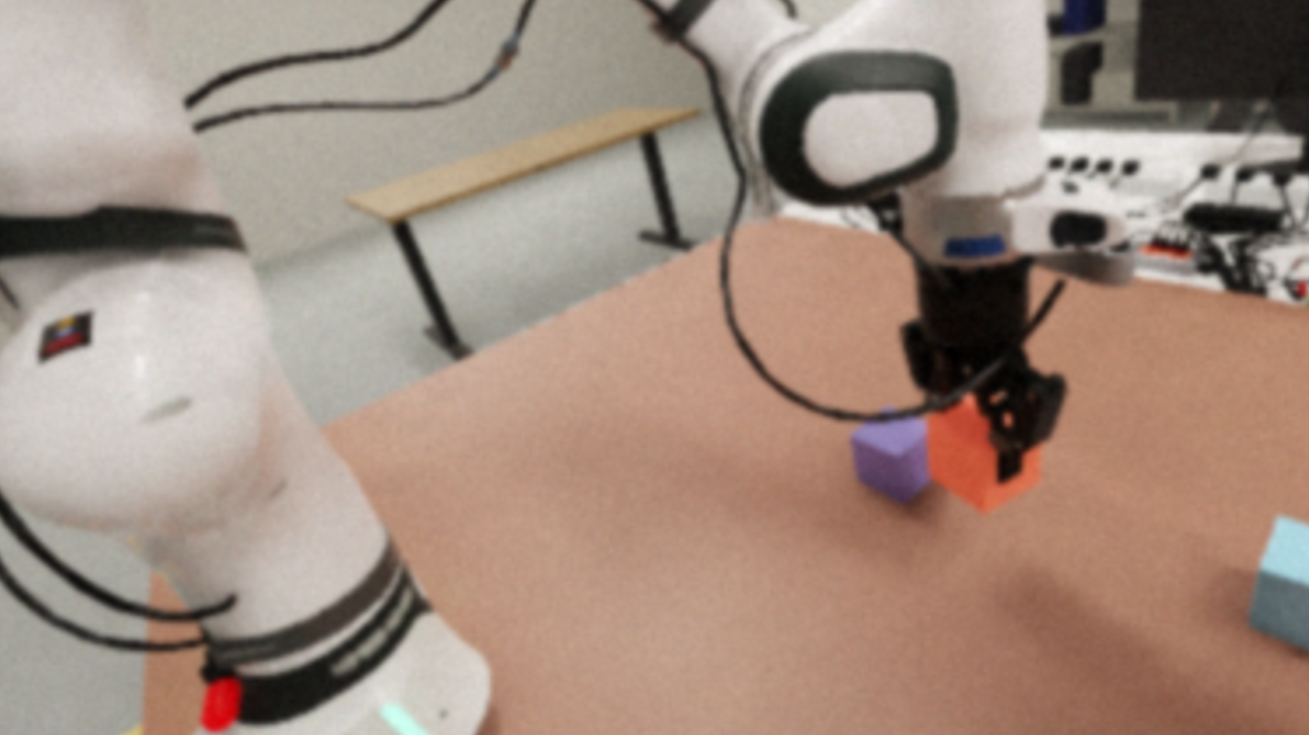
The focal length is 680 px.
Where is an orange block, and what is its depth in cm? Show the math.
Position in the image: (957, 449)
Endpoints: (927, 420), (1026, 489)
Size in the image = √((1026 − 927)² + (489 − 420)²) = 121 px
Actual size ≈ 9.1 cm
Depth = focal length × actual size / size in the image = 680 × 9.1 / 121 = 51.1 cm
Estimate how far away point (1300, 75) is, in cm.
109.8
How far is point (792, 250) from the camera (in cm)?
131.5
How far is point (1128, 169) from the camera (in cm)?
122.5
